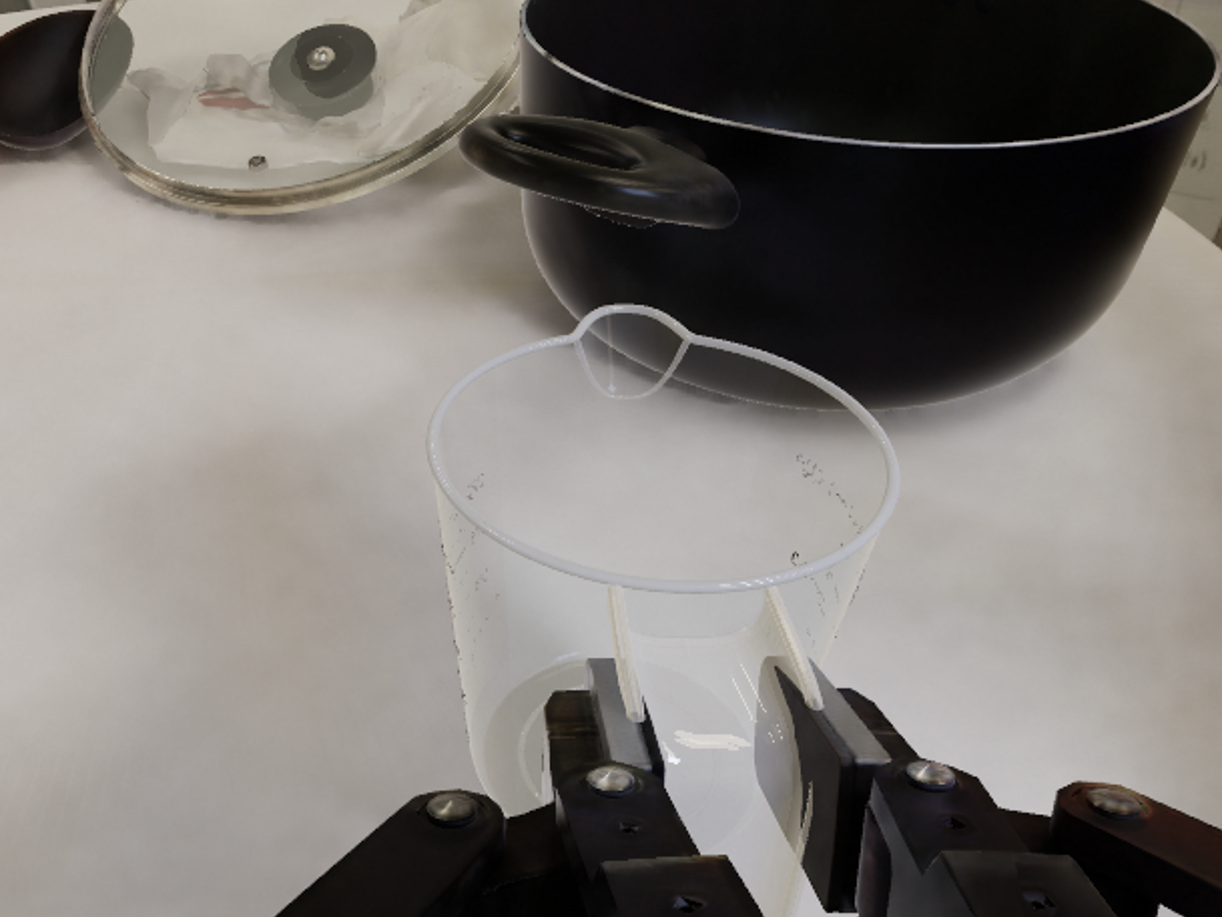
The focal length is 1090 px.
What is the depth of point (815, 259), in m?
0.34
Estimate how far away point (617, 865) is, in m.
0.10
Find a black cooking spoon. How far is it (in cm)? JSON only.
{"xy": [27, 111], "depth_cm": 59.6}
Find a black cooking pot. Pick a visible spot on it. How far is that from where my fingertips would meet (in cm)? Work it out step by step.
Where the fingertips would meet: pixel (690, 716), depth ~ 17.0 cm
Black cooking pot: pixel (763, 165), depth ~ 32.4 cm
Forward = object depth - fingertip depth = 32.4 - 17.0 = 15.4 cm
Right of the fingertips ~ 4.7 cm
Down from the fingertips ~ -14.1 cm
Straight-line distance = sqrt(forward**2 + right**2 + down**2) = sqrt(15.4**2 + 4.7**2 + (-14.1)**2) = 21.4 cm
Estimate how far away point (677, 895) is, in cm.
9.5
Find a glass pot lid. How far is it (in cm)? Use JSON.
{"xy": [306, 49], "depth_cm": 58.7}
